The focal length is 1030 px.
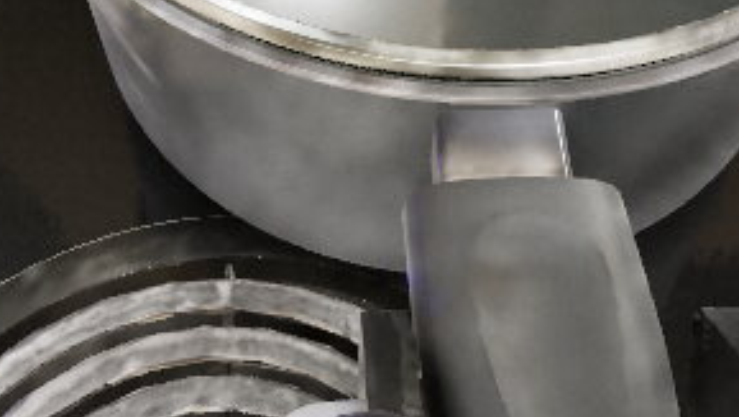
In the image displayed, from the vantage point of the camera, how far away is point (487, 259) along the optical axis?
0.160 m

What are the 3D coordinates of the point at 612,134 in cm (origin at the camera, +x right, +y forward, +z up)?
(4.5, 19.3, 1.4)

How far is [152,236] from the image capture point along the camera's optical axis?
0.252 metres

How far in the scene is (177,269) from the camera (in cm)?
25.0

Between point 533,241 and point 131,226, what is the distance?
0.417ft

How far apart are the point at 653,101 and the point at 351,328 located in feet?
0.279

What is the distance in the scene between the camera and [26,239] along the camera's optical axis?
0.255 meters

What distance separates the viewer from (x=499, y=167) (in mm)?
174

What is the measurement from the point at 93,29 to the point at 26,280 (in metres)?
0.083

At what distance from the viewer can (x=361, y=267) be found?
0.248 metres

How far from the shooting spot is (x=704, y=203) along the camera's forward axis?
0.265 meters

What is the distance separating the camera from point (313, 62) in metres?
0.174

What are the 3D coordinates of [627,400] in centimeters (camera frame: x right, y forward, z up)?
(3.6, 14.3, -2.6)

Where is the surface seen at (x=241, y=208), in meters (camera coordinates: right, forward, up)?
(-0.029, 0.236, 0.000)

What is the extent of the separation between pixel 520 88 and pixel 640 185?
5.6cm

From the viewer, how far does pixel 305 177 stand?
0.689 feet
